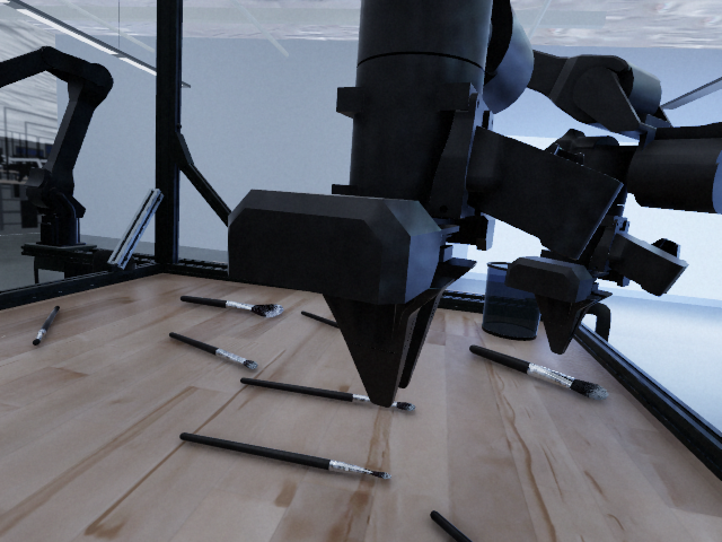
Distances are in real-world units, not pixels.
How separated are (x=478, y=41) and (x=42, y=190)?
941 mm

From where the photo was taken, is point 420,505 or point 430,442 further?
point 430,442

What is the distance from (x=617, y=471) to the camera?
0.293 m

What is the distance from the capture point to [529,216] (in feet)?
0.512

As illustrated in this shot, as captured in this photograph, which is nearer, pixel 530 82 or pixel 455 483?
pixel 455 483

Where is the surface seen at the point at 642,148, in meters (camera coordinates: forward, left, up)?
(0.346, -0.233, 0.101)

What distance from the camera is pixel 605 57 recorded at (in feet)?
1.192

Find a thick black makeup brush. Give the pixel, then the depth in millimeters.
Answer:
(528, 367), 451 millimeters

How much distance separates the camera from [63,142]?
0.852 metres

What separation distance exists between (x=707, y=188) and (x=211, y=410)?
1.342 ft

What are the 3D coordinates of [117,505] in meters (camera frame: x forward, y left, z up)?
(0.222, 0.129, -0.124)

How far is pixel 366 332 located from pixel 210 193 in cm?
67.0

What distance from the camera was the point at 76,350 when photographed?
1.365 feet

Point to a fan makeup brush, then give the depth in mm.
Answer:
(260,311), 586 mm

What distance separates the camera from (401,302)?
4.44 inches

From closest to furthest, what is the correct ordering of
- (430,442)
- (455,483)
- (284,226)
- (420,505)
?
1. (284,226)
2. (420,505)
3. (455,483)
4. (430,442)

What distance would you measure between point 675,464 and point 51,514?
401mm

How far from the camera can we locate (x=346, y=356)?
465 millimetres

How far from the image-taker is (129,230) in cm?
73.2
